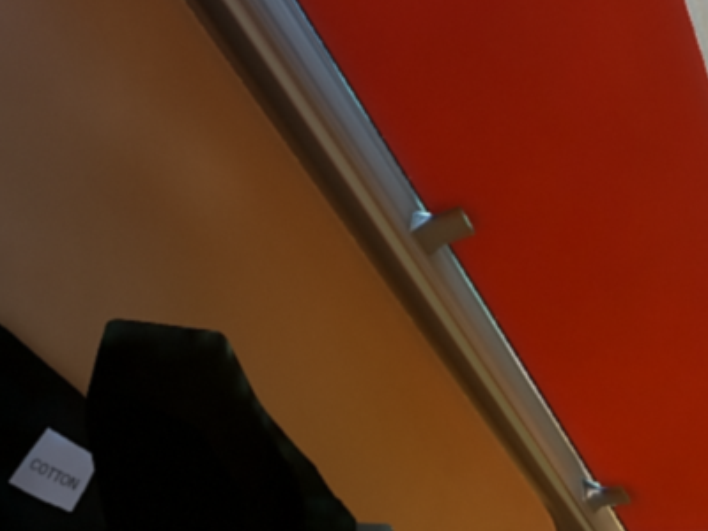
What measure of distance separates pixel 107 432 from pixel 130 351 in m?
0.052

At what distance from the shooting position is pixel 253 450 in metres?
0.132

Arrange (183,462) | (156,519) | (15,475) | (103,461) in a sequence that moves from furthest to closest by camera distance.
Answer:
(15,475) > (103,461) > (156,519) > (183,462)

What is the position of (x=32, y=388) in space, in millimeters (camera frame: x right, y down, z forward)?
(-176, 68, 295)

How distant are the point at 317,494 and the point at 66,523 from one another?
0.781ft

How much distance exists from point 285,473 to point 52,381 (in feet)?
0.768

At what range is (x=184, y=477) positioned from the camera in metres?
0.153

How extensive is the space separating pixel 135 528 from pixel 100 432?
0.046m

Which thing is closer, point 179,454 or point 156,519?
point 179,454

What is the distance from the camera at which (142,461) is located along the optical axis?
0.181m

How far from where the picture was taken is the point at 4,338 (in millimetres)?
289

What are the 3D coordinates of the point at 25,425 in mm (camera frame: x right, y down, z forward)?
(-175, 85, 286)

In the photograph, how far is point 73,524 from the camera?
0.961 feet

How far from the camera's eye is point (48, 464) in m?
0.289

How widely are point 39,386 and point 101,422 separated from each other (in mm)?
111

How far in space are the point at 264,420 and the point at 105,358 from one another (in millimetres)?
107

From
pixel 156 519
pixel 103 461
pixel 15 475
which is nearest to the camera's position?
pixel 156 519

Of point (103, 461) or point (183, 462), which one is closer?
point (183, 462)

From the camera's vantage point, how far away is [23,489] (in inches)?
10.79

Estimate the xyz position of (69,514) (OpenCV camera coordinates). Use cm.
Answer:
(-15.3, 13.3, 29.3)

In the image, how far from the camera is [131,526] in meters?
0.195

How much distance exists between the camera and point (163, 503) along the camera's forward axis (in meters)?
0.171
